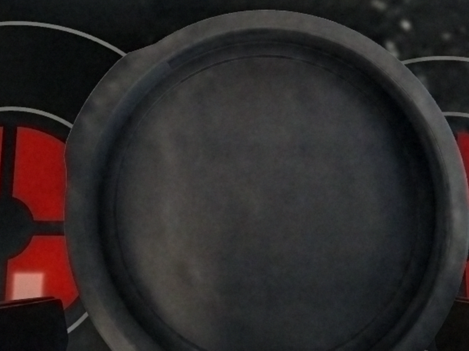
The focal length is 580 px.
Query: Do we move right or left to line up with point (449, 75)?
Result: Right
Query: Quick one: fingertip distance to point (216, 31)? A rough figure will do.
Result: About 6cm
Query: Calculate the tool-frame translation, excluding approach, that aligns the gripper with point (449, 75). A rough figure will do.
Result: Right 5cm and up 3cm
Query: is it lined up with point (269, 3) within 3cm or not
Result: Nope
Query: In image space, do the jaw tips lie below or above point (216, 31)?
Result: Below
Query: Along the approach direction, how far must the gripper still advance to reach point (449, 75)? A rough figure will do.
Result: About 6cm
